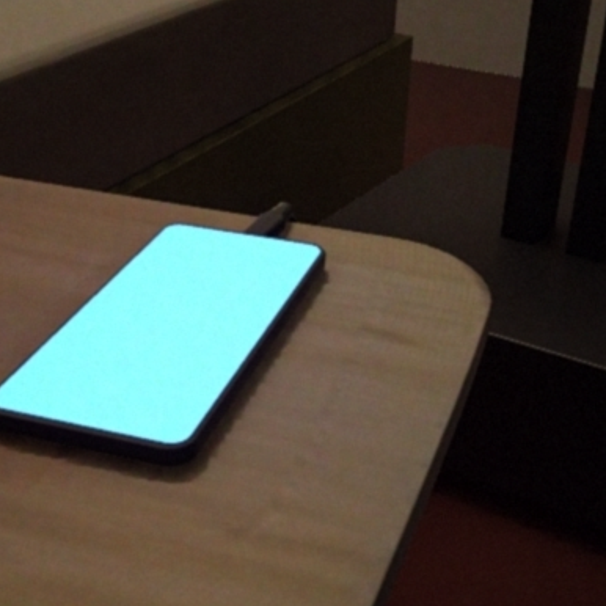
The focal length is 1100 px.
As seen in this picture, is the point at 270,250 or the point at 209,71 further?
the point at 209,71

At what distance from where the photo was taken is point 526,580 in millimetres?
1285

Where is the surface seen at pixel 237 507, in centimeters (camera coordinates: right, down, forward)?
(-1.9, 6.1, 32.1)

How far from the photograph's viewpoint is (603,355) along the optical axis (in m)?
1.253

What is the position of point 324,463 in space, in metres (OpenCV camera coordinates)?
(0.007, 0.050, 0.342)

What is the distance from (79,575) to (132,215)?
9.66 inches

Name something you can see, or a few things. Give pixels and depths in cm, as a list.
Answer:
- phone (164, 352): 38.2 cm
- black charging cable (269, 225): 48.5 cm

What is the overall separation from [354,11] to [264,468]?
1.616 m

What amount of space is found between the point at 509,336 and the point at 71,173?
1.785 ft

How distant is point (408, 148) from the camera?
8.510 ft

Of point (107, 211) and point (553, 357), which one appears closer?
point (107, 211)

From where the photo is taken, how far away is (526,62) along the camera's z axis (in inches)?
55.97

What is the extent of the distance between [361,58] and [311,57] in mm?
205

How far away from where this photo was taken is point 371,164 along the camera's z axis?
206.2 centimetres

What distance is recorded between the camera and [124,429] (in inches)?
13.36

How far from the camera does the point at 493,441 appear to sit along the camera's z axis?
1.347 meters

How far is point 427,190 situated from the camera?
168.0 cm

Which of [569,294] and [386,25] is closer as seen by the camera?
[569,294]
